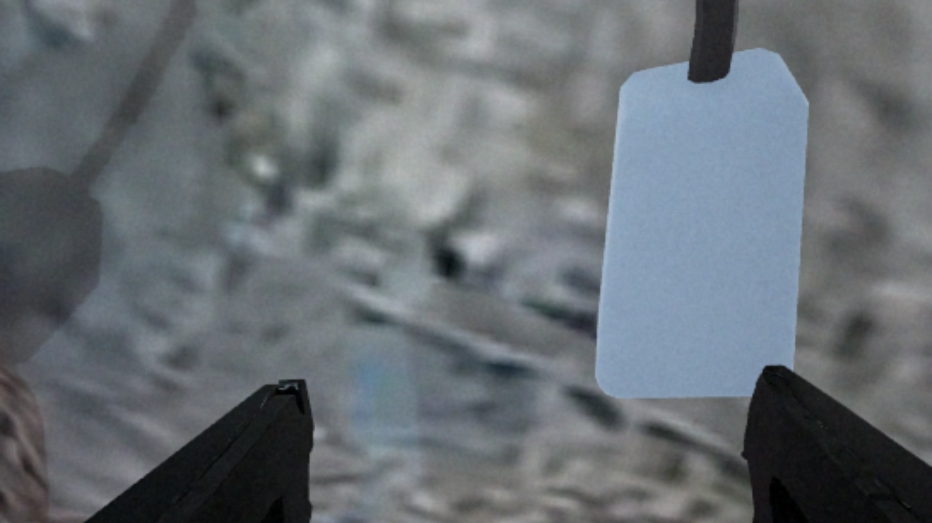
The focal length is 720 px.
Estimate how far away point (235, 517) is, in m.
0.070
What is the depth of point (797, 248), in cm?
11.9
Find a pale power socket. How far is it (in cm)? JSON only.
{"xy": [736, 315], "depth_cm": 12.4}
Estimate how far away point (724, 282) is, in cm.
12.1
